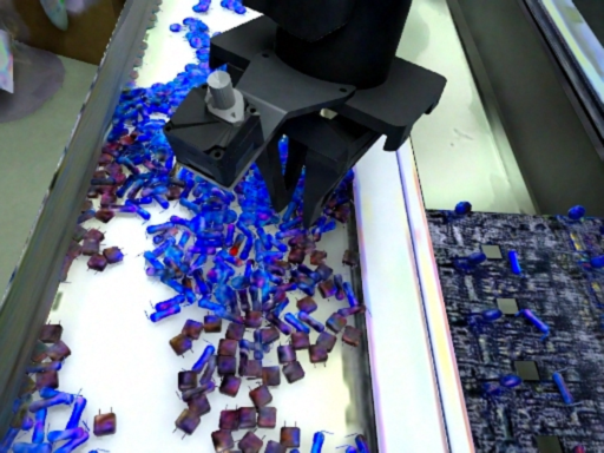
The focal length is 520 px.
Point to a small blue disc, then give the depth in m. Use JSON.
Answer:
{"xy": [194, 32], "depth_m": 0.473}

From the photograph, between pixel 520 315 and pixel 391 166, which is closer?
pixel 520 315

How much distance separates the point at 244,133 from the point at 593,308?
10.87 inches

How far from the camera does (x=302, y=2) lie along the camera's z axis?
202 millimetres

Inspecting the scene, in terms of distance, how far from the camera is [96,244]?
12.50 inches

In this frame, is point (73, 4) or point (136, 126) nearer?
point (136, 126)

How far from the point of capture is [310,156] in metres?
0.242

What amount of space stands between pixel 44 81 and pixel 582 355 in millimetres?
612

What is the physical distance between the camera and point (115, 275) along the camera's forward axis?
31.2 cm

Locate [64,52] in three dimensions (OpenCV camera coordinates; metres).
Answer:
(-0.296, -0.216, 0.642)

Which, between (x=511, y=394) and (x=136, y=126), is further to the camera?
(x=136, y=126)

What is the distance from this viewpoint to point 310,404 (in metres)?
0.272

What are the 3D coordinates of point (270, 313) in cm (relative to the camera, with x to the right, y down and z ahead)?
(-1.8, 4.9, 29.4)

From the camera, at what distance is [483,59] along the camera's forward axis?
71.8 cm

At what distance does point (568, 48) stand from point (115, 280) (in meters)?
0.489

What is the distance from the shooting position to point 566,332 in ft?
1.057

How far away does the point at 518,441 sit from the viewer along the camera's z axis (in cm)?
27.6

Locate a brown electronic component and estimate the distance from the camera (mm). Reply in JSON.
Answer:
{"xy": [248, 447], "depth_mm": 251}

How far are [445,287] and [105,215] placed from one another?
0.225 m
